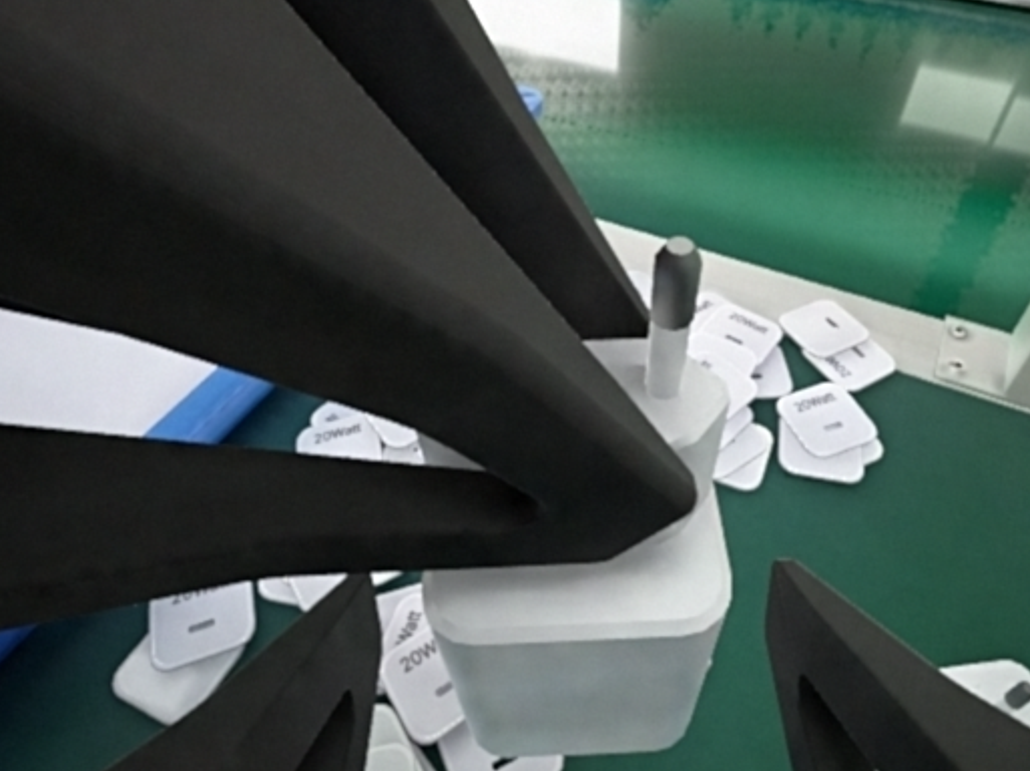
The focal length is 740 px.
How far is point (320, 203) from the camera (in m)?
0.032
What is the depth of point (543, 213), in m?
0.065
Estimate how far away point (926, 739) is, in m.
0.062
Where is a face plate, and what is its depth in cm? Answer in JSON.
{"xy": [822, 410], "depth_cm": 29.8}
